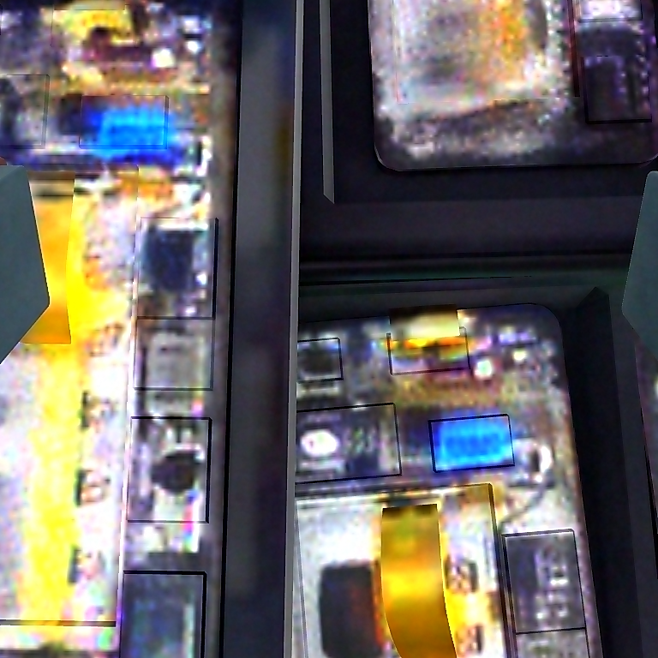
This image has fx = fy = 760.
What is the distance between the camera and the point at (492,307)?
Options: 18.6 centimetres | 12.2 centimetres
18.6 centimetres
What is the distance between the camera and the black tray at pixel (251,579)?
Options: 24.1 centimetres | 14.2 centimetres | 41.0 centimetres | 8.3 centimetres
14.2 centimetres
What is the distance between the camera and the point at (86,132)?
Options: 73.3 centimetres | 16.6 centimetres | 34.9 centimetres
16.6 centimetres
